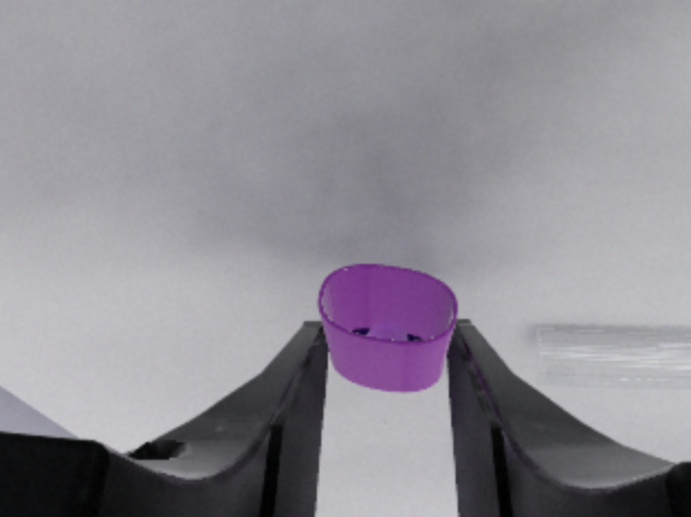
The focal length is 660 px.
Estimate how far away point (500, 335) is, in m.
0.184
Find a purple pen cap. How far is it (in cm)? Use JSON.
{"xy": [403, 313], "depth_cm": 14.6}
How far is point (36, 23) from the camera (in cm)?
11.6
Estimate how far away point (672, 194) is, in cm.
13.1
